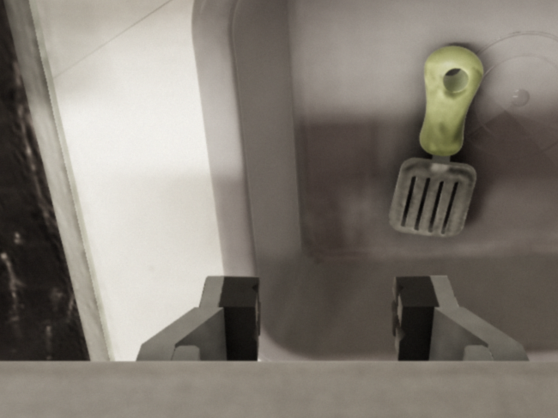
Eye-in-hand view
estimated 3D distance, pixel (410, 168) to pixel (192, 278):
4.0 in
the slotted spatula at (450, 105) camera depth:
10.5 in
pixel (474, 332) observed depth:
6.2 in
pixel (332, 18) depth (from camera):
10.7 in
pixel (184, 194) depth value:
9.5 in
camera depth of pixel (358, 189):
12.0 in
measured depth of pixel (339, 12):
10.7 in
